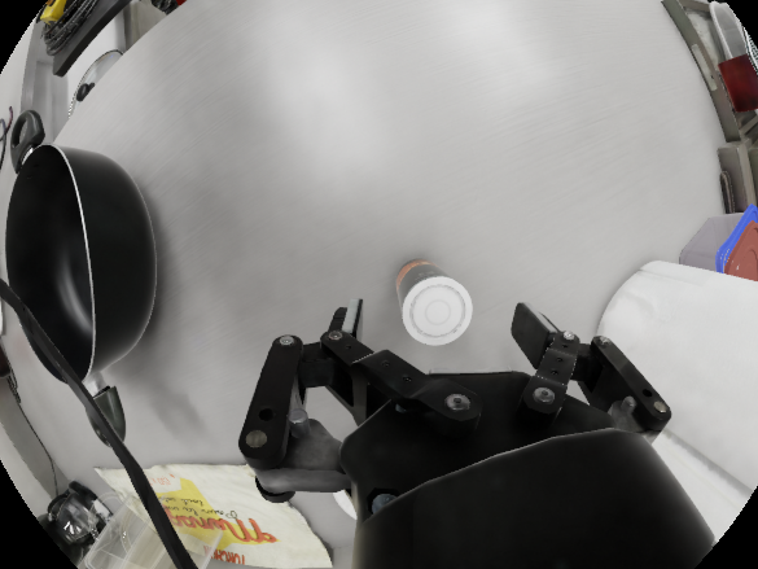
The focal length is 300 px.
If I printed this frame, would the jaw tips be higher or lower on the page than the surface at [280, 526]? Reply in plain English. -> In the frame, the jaw tips appear higher than the surface at [280, 526].
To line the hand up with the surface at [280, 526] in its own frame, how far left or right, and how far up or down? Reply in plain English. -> The sideways and vertical offset from the gripper's axis to the surface at [280, 526] is 18.9 centimeters left and 39.1 centimeters down.
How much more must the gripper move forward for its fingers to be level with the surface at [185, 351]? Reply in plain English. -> 6.5 centimeters ahead.
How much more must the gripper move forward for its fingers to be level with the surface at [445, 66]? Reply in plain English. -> 11.4 centimeters ahead.
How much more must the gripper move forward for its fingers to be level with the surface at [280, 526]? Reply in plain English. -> 1.3 centimeters ahead.
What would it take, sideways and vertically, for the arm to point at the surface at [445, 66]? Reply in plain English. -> The offset is 2.3 centimeters right and 17.8 centimeters up.
